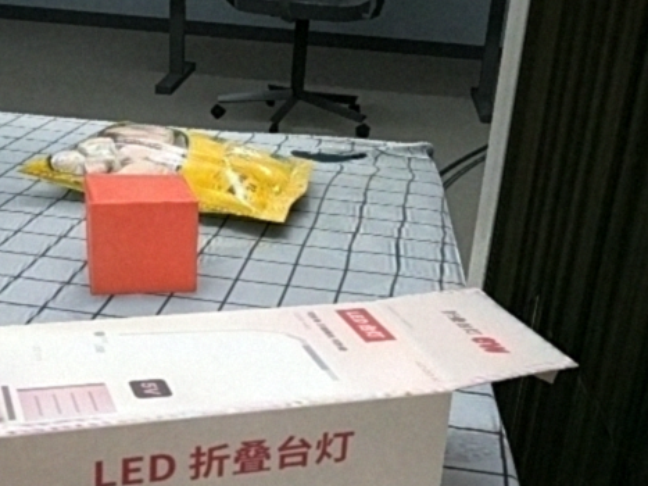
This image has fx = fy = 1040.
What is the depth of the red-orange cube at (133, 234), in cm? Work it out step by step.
Actual size ≈ 7.6 cm
Edges: (86, 234), (198, 234)
Size in pixels = 198 − 86 = 112 px
Distance = focal length × actual size ÷ size in pixels = 1040 × 7.6 ÷ 112 = 70.6 cm
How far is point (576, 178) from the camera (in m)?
1.38
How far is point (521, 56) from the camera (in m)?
1.48
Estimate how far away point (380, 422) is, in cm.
43.3
